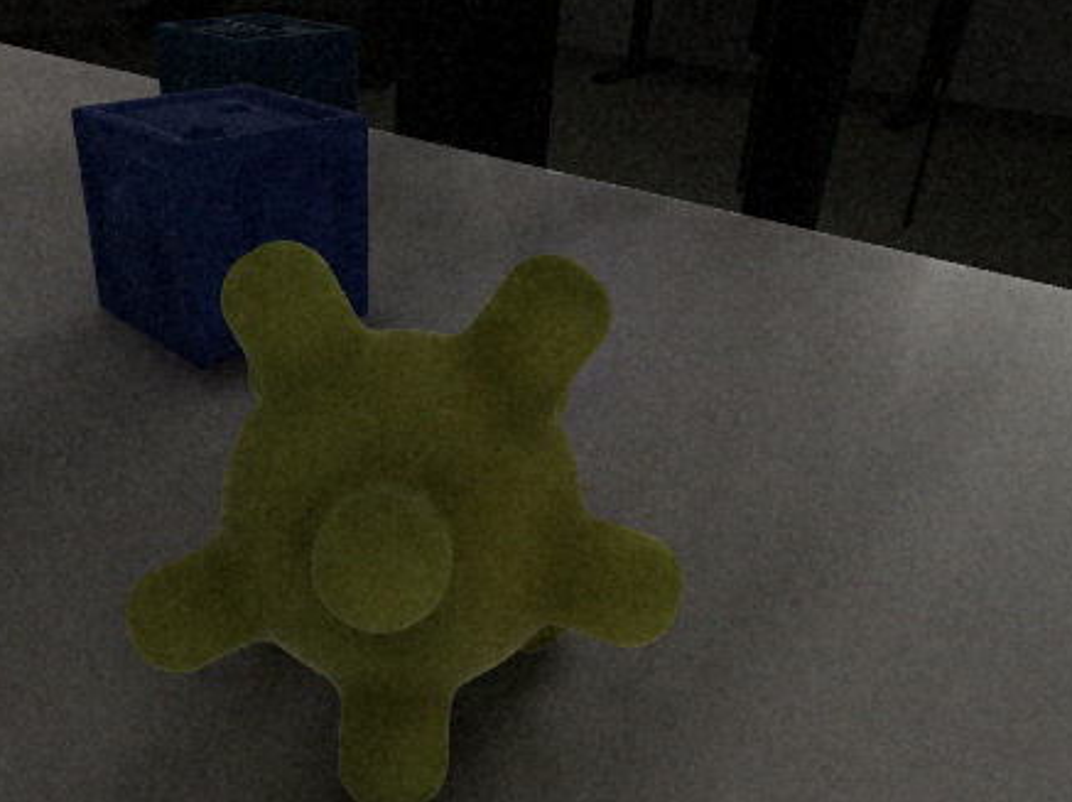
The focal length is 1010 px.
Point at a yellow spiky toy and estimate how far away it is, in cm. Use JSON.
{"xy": [401, 459], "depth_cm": 11.4}
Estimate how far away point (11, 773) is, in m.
0.138
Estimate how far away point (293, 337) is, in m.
0.119
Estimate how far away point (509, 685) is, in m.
0.155
